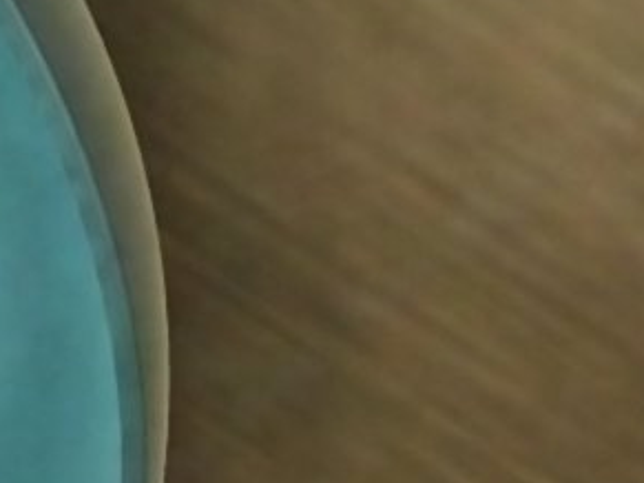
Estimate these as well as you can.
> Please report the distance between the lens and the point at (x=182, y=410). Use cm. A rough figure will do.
Approximately 24cm.
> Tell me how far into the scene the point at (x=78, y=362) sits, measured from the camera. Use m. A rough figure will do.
It's about 0.22m away.
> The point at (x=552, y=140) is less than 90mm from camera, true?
no
